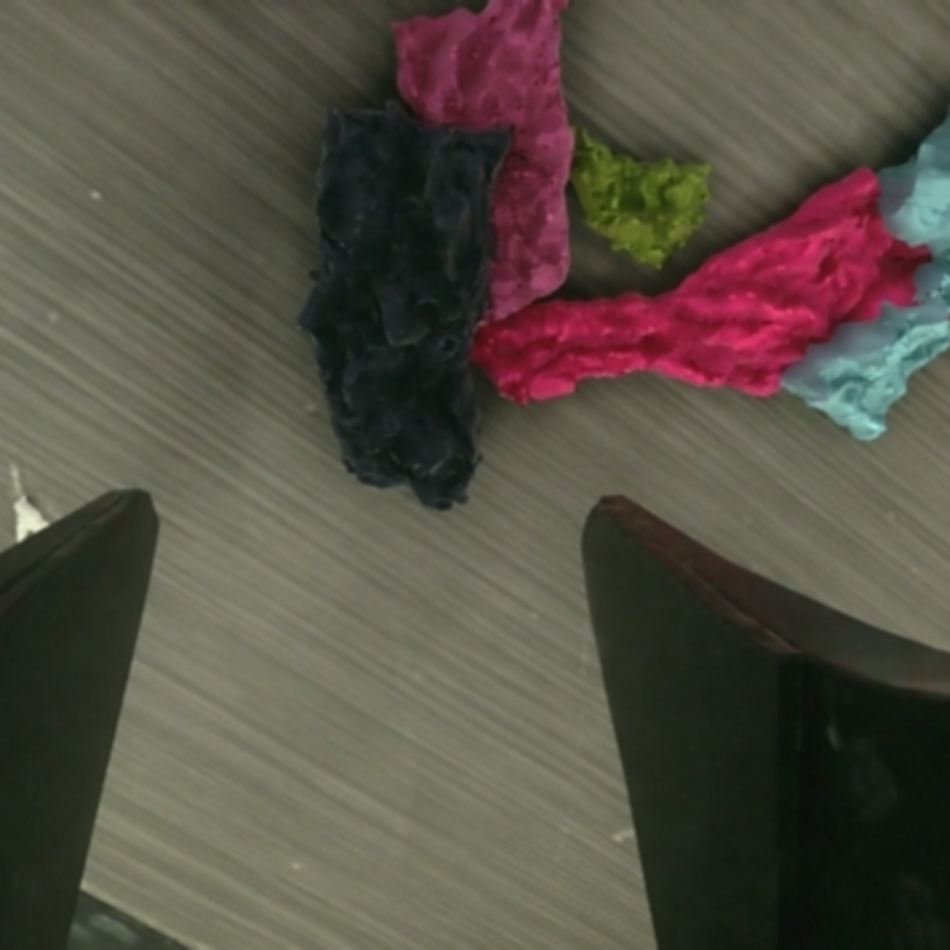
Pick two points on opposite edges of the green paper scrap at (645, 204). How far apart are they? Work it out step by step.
Actual size ≈ 3.1 cm
Opposite edges: (572, 183), (702, 221)
Size in pixels = √((702 − 572)² + (221 − 183)²) = 135 px
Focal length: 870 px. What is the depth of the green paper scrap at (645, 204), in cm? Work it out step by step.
Distance from the camera = focal length × actual size ÷ size in pixels = 870 × 3.1 ÷ 135 = 20.0 cm
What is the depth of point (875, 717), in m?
0.07
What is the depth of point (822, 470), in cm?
22.0
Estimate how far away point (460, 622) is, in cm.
23.5
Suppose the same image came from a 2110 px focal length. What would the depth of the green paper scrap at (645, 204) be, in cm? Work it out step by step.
Distance from the camera = focal length × actual size ÷ size in pixels = 2110 × 3.1 ÷ 135 = 48.5 cm
